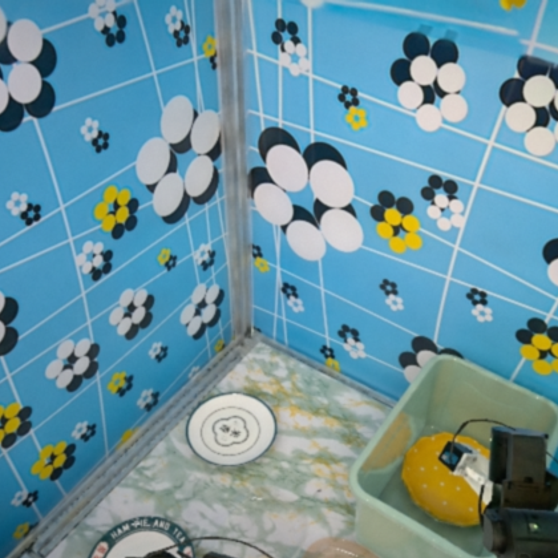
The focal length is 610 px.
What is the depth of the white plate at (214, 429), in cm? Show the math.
Actual size ≈ 18.2 cm
Edges: (186, 429), (277, 429)
Size in pixels = 277 - 186 = 91 px
Depth = focal length · actual size / size in pixels = 610 · 18.2 / 91 = 122.0 cm
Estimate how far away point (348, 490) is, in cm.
115.2
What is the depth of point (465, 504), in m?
1.124
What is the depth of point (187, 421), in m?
1.229
